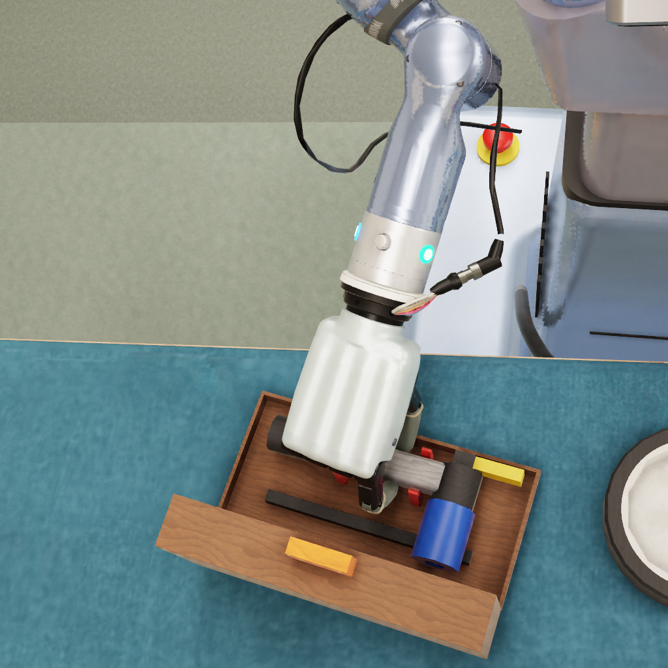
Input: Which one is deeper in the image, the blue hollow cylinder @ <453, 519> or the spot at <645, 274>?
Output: The spot at <645, 274>
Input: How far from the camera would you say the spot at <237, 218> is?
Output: 78.7 inches
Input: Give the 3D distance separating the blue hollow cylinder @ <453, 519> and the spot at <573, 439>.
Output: 5.2 inches
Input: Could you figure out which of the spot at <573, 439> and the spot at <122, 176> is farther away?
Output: The spot at <122, 176>
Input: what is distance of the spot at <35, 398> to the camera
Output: 40.6 inches
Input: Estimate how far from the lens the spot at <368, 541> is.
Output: 37.0 inches
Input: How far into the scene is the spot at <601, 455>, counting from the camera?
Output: 37.3 inches
